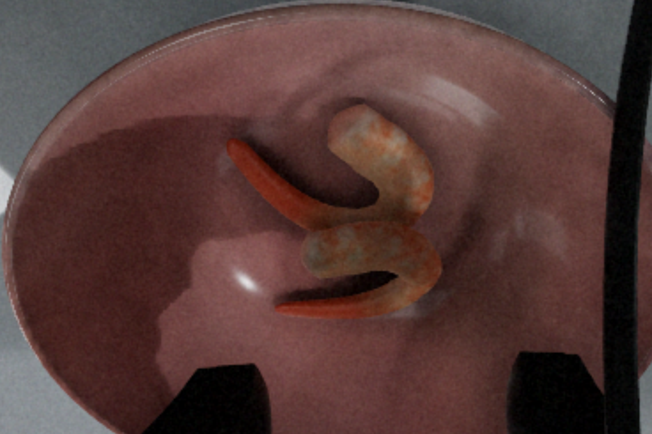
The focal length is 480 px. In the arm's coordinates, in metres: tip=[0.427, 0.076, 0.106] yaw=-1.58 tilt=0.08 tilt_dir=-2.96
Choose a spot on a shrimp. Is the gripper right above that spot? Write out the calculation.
Shrimp: at (369, 156)
Going straight down, the gripper lands at: (384, 237)
Gap right in the picture ≈ -0.004 m
Gap up in the picture ≈ 0.035 m
Picture right, in the arm's axes = (cos(yaw), sin(yaw)) = (cos(-1.58), sin(-1.58)) = (-0.009, -1.000)
Picture up, in the arm's axes = (-sin(yaw), cos(yaw)) = (1.000, -0.009)
Move = gap right * picture right + gap up * picture up = -0.004 * (-0.009, -1.000) + 0.035 * (1.000, -0.009) = (0.035, 0.004) m
New position = tip + move = (0.427, 0.076) + (0.035, 0.004) = (0.462, 0.080) m
Distance to move = sqrt(0.035^2 + 0.004^2) = 0.035 m
Lined up (within 0.02 m)? 0.035 >= 0.02, so no
